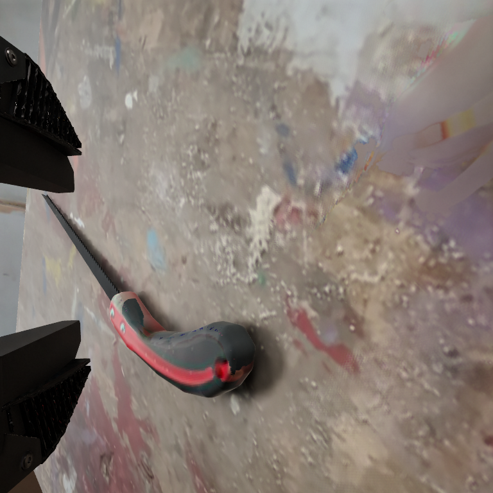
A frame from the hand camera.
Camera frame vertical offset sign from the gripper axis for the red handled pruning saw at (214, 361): down
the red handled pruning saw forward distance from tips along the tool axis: 5 centimeters
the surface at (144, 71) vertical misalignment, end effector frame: 13 centimeters up
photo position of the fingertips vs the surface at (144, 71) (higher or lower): lower
